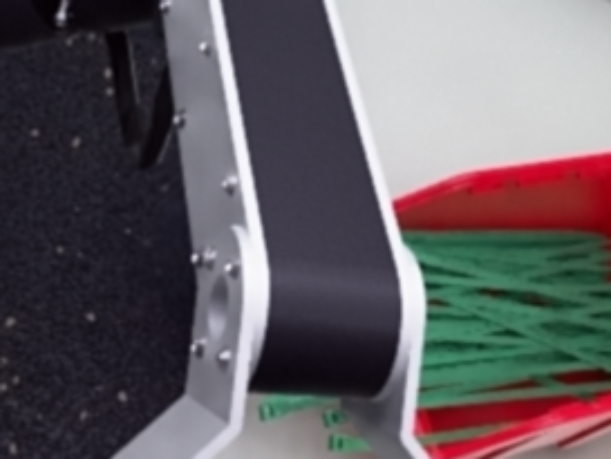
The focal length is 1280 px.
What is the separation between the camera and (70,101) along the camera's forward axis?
2.492ft

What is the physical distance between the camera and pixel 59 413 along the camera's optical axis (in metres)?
0.688

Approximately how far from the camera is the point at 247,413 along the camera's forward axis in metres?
0.741

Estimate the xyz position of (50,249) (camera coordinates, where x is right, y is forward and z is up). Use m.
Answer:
(-0.143, 0.721, -0.011)

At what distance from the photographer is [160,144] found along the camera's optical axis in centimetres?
45.5

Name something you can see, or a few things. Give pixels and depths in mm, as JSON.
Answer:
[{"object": "green zip ties", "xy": [482, 301], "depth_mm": 745}]

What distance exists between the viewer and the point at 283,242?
0.268 m

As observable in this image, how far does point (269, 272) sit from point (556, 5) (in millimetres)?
735

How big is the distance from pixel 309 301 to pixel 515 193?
49.5 cm

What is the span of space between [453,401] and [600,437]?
0.527 ft

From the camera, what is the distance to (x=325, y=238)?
27.3cm

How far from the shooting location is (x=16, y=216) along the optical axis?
721 millimetres

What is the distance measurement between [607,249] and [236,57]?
60.7cm

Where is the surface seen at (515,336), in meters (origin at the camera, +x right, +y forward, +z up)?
(0.124, 0.765, -0.063)

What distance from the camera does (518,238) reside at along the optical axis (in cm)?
80.5
